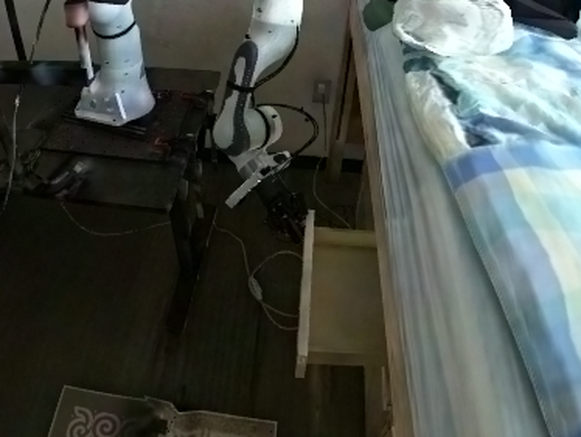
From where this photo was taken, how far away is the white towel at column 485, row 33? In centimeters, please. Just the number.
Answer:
75
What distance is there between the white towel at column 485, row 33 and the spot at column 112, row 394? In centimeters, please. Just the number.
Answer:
146
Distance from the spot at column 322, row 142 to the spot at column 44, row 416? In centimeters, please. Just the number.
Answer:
158
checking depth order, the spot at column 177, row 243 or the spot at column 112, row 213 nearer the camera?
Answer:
spot at column 177, row 243
